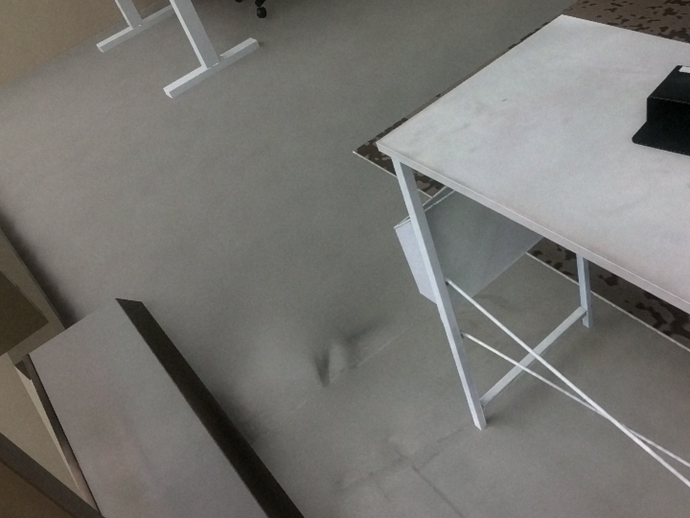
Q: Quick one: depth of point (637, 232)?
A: 68 cm or so.
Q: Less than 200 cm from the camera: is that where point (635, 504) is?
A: yes
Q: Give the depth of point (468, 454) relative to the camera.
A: Maybe 140 cm.
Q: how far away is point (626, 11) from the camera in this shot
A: I'd say 249 cm.
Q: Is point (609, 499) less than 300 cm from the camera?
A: yes
